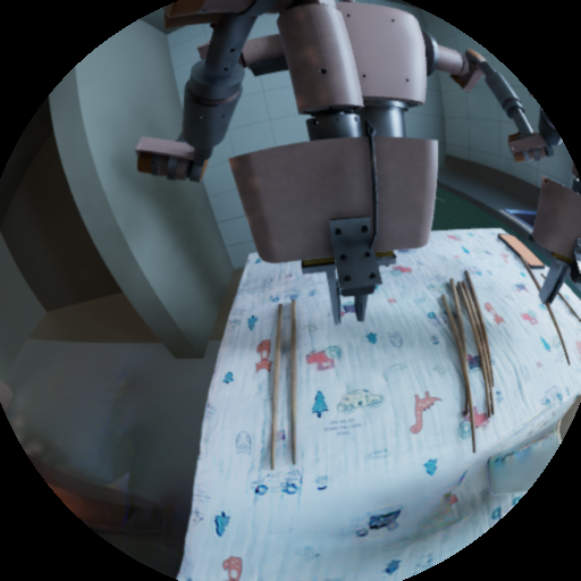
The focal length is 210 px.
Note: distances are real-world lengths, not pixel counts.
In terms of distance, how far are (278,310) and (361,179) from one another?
0.247 metres

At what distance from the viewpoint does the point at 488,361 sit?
0.599 feet

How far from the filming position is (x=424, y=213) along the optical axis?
4.86 inches

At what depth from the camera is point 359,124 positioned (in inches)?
4.00

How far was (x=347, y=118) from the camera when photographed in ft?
0.313

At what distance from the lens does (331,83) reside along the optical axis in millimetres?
78

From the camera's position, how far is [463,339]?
0.708 ft

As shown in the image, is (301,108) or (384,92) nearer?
(301,108)

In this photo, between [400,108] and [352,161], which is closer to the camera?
[352,161]

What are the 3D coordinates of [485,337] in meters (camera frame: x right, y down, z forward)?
(0.272, 0.066, 0.207)

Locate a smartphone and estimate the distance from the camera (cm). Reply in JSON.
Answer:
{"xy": [513, 240], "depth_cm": 35.1}

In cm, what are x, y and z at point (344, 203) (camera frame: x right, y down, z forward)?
(3.4, -5.5, 12.6)

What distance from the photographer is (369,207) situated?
125 millimetres

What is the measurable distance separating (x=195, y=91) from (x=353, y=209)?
0.179m

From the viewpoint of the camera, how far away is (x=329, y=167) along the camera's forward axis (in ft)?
0.364

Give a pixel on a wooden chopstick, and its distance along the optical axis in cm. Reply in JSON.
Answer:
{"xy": [445, 303], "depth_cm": 26.9}

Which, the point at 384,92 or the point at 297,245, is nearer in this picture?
the point at 297,245

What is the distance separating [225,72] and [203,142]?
0.349 ft

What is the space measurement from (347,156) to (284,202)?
49 millimetres
